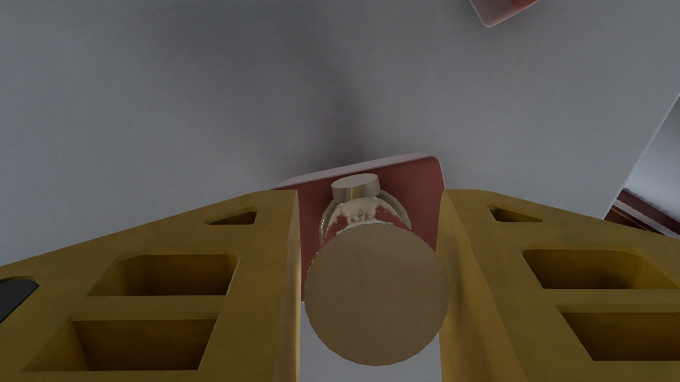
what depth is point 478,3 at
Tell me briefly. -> Estimated at 5.4 inches.
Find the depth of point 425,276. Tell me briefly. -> The camera is 2.7 inches from point 425,276.
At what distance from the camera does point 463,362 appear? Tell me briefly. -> That's 2.6 inches.
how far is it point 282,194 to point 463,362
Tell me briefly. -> Estimated: 1.1 inches.
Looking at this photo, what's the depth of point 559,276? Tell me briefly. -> Roughly 2.6 inches from the viewpoint.
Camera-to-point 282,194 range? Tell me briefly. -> About 3.1 inches.
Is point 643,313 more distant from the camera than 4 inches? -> No.
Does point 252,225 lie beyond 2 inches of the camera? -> Yes.
